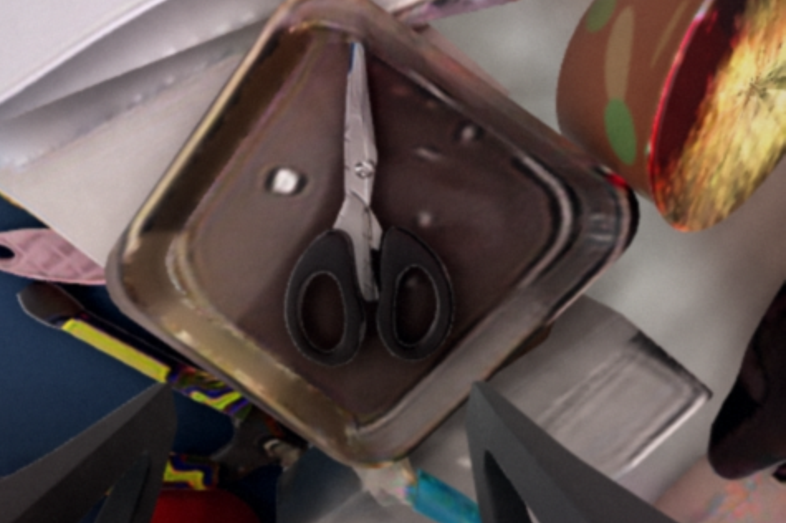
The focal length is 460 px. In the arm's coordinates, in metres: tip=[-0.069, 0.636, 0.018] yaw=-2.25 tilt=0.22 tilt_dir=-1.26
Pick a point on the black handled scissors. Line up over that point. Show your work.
Black handled scissors: at (326, 247)
Going straight down, the gripper lands at: (309, 283)
Gap right in the image ≈ 0.006 m
Gap up in the image ≈ 0.018 m
Image right, in the arm's axes = (cos(yaw), sin(yaw)) = (cos(-2.25), sin(-2.25)) = (-0.628, -0.778)
Image up, in the arm's axes = (-sin(yaw), cos(yaw)) = (0.778, -0.628)
Move = gap right × image right + gap up × image up = 0.006 × (-0.628, -0.778) + 0.018 × (0.778, -0.628) = (0.010, -0.016) m
Goal = tip + move = (-0.069, 0.636) + (0.010, -0.016) = (-0.059, 0.620) m
Length of the move = √(0.010² + (-0.016)²) = 0.019 m
Lined up before the move (within 0.02 m)? 0.019 < 0.02, so yes
